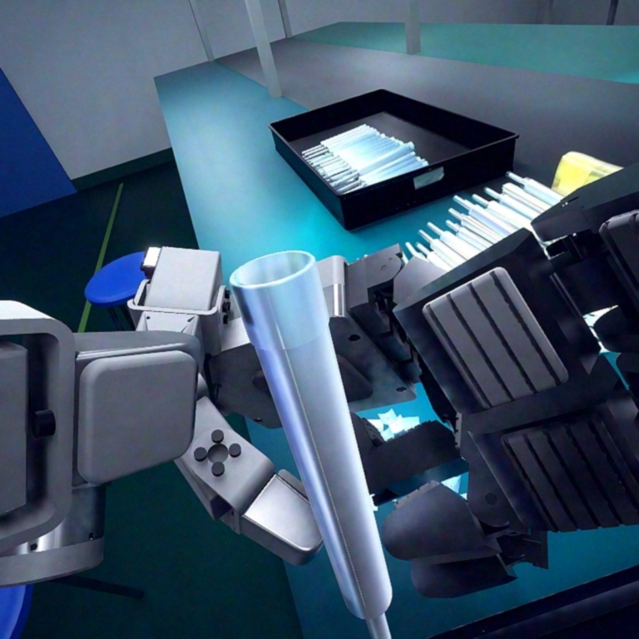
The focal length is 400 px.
The photo places the black tray at 454,170 at a depth of 646 millimetres.
Relative to the camera, the spot at pixel 562,507 sits at a depth of 72 millimetres.
The camera's distance to the long whitish cylinder at 463,248 comes out to 489 millimetres.
Seen from the camera, the long tube at 290,298 lies at a depth of 70 millimetres.
